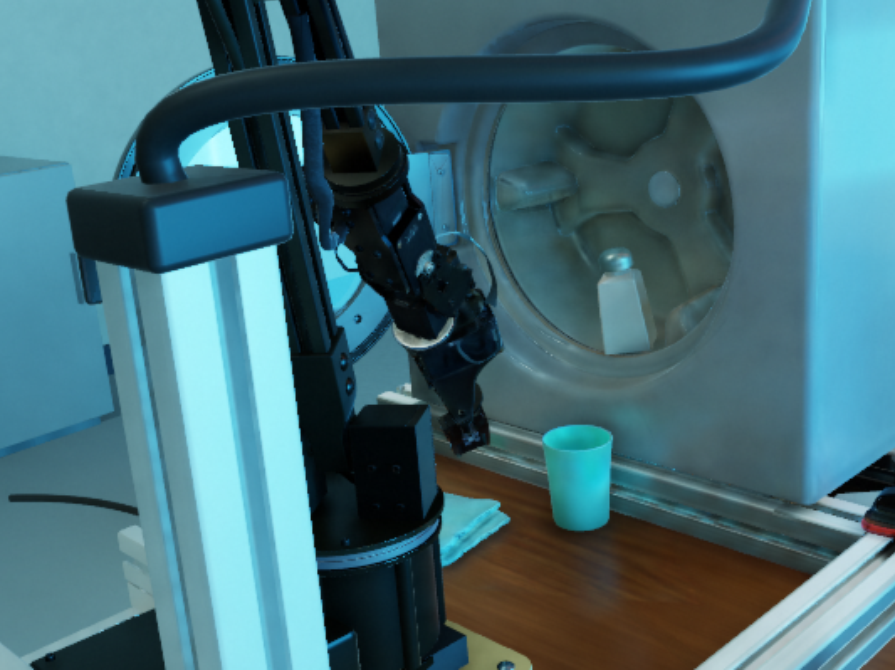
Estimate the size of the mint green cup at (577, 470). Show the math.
Real size ≈ 7.7 cm
Opposite edges: (577, 424), (577, 530)
Size in the image = 530 − 424 = 106 px
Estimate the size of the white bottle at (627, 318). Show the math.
Real size ≈ 6.2 cm
Opposite edges: (622, 270), (631, 352)
Size in the image = √((631 − 622)² + (352 − 270)²) = 82 px
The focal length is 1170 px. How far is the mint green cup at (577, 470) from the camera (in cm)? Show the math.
Distance from the camera = focal length × real size ÷ size in the image = 1170 × 7.7 ÷ 106 = 85.0 cm
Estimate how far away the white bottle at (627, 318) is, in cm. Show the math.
Distance from the camera = focal length × real size ÷ size in the image = 1170 × 6.2 ÷ 82 = 88.5 cm
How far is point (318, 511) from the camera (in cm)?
57.1
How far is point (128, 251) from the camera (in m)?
0.304
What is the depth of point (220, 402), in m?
0.321
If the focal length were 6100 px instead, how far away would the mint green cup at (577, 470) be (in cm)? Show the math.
Distance from the camera = focal length × real size ÷ size in the image = 6100 × 7.7 ÷ 106 = 443.1 cm
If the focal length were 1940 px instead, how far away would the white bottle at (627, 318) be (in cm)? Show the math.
Distance from the camera = focal length × real size ÷ size in the image = 1940 × 6.2 ÷ 82 = 146.7 cm
